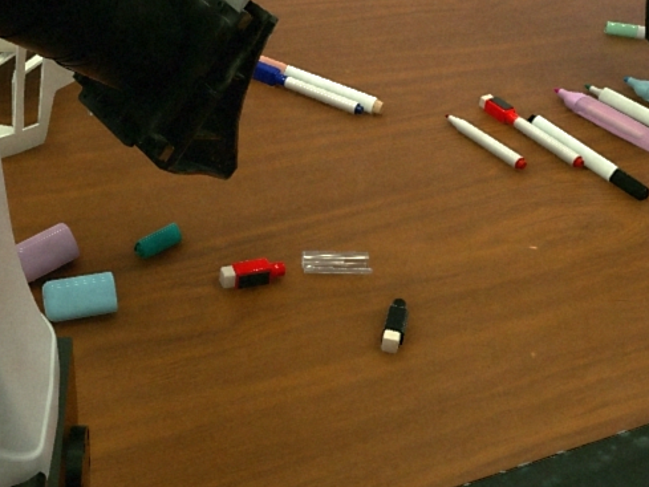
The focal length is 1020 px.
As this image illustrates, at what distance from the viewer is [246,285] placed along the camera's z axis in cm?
62.8

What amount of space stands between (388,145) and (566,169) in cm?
14.0

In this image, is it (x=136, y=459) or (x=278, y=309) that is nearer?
(x=136, y=459)

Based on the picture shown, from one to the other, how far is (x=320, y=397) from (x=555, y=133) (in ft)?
1.180

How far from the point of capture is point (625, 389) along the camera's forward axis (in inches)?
23.46

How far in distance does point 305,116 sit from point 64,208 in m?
0.225

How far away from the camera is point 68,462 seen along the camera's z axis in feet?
1.054

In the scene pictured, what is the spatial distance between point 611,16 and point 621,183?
0.351 metres

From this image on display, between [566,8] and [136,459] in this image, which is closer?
[136,459]

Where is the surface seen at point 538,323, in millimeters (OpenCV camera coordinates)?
(134, 50, 636)

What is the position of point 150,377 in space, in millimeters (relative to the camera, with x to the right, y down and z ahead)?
(-96, 74, 561)

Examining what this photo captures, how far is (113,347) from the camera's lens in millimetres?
578

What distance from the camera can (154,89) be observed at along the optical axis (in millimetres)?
517

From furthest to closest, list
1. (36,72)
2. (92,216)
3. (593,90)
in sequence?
(593,90)
(36,72)
(92,216)

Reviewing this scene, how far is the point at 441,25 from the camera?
990mm

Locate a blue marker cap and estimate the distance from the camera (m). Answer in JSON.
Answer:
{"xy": [263, 72], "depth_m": 0.847}

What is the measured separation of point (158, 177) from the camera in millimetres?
722

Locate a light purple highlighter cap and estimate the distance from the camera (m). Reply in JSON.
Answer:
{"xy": [53, 240], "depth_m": 0.617}

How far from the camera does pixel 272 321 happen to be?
2.001ft
